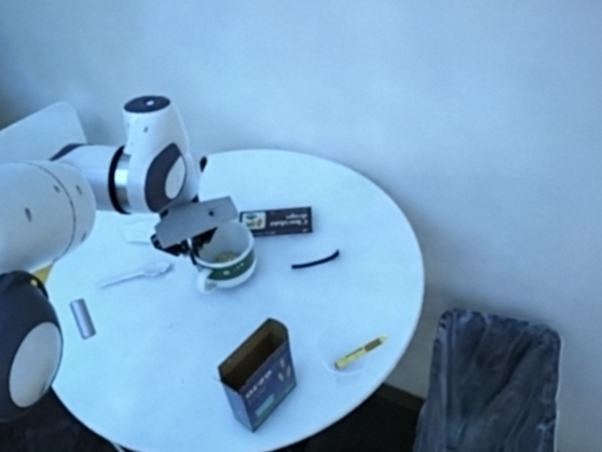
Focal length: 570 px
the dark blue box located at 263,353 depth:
90.0 cm
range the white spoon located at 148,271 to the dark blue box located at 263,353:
37.4 cm
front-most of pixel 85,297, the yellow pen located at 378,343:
the yellow pen located at 378,343
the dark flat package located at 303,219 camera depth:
119.8 cm
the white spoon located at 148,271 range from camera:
115.6 cm
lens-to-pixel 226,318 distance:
106.3 cm
